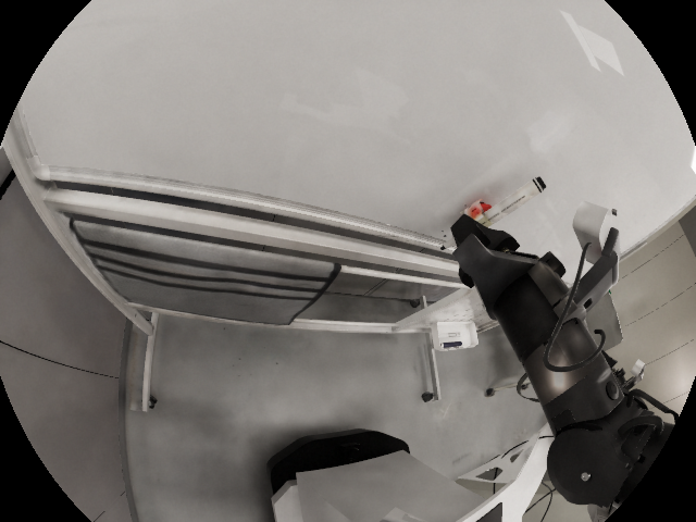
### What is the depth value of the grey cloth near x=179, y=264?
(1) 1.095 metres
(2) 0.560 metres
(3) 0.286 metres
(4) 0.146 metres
3

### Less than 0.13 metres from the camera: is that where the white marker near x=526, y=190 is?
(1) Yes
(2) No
2

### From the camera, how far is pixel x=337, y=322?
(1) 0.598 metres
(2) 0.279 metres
1

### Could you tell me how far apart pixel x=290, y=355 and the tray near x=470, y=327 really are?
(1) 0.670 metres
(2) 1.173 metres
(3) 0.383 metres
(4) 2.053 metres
1

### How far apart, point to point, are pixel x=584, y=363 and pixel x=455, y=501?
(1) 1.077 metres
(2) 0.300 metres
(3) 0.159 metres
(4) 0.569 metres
4

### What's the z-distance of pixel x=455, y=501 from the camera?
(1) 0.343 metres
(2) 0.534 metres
1

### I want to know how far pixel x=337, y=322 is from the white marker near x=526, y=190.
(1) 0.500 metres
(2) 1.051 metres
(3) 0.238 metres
1

